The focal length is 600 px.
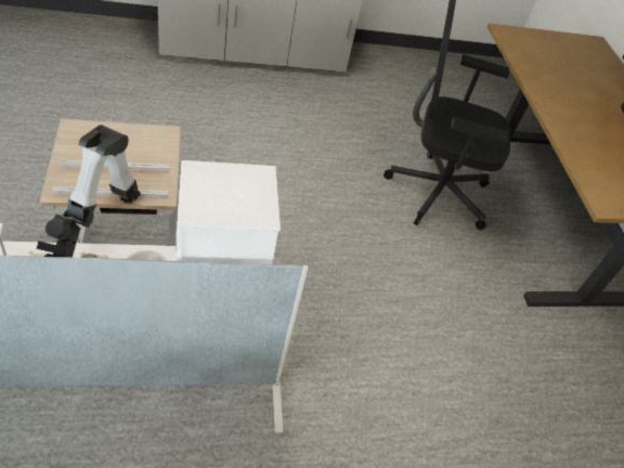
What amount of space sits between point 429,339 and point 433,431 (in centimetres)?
44.5

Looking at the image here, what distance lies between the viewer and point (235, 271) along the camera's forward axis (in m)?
1.90

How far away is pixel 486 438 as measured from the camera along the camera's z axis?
2.48m

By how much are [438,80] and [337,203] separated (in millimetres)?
884

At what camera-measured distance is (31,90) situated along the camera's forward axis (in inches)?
135.83

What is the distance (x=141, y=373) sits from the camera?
7.621 feet

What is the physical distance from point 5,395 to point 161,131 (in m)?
1.16

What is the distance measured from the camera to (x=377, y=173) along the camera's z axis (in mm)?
3468

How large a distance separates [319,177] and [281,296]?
1459 mm

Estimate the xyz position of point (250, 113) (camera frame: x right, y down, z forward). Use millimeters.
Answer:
(-364, -724, 3641)

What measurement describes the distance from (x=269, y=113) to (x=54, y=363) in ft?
6.54

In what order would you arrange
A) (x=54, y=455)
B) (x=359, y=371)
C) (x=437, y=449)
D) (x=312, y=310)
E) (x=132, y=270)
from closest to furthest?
1. (x=132, y=270)
2. (x=54, y=455)
3. (x=437, y=449)
4. (x=359, y=371)
5. (x=312, y=310)

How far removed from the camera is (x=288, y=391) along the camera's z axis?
2.48 m

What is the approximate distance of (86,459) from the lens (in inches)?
86.23

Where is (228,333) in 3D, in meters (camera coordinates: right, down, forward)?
(-0.296, 0.351, 2.159)

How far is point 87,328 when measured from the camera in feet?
6.79

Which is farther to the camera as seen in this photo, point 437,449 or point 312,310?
point 312,310

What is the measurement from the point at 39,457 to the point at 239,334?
818mm

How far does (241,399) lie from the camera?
2429mm

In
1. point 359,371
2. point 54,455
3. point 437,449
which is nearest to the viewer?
point 54,455

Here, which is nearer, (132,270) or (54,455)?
(132,270)

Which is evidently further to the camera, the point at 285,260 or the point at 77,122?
the point at 285,260

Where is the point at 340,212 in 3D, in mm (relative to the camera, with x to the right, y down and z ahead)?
(154, -113, 3210)
